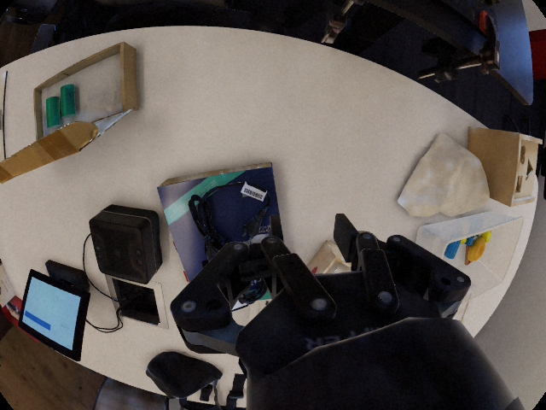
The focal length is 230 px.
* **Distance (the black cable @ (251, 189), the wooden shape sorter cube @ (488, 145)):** 0.476 m
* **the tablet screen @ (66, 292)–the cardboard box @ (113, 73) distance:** 0.500 m
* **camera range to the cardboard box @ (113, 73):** 0.282 m
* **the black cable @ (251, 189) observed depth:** 0.296 m
